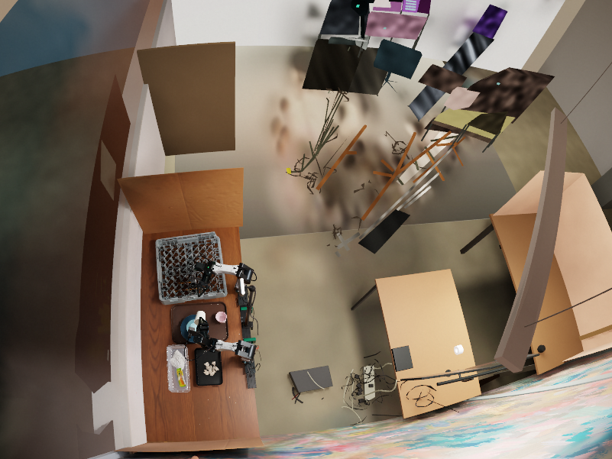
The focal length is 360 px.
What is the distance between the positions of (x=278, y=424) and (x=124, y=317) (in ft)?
5.58

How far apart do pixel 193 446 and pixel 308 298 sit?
1.92 meters

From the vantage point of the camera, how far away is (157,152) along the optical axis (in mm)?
3474

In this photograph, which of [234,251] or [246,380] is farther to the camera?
[234,251]

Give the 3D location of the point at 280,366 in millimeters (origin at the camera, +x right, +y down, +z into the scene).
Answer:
(-226, 1244, 3080)

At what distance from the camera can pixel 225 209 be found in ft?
8.42

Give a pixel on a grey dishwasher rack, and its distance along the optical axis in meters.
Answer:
(215,295), 2.482 meters

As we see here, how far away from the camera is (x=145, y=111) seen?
2899mm

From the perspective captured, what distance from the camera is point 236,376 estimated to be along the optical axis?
2.29 metres

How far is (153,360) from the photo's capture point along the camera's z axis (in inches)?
88.01

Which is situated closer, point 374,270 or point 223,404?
point 223,404

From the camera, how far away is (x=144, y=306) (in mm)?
2402

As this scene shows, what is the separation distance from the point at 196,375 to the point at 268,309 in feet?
3.88

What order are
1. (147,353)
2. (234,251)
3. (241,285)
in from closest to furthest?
1. (241,285)
2. (147,353)
3. (234,251)

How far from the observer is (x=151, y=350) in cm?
226.7

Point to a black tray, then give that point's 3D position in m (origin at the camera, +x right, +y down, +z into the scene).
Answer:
[201, 380], at (-0.709, 1.036, 2.232)

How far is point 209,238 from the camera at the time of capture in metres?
2.74

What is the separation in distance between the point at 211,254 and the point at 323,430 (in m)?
1.81

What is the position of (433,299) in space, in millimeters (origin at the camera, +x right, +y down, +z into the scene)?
(1049, 565, 2777)

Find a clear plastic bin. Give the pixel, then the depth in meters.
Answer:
(175, 387), 2.173 meters
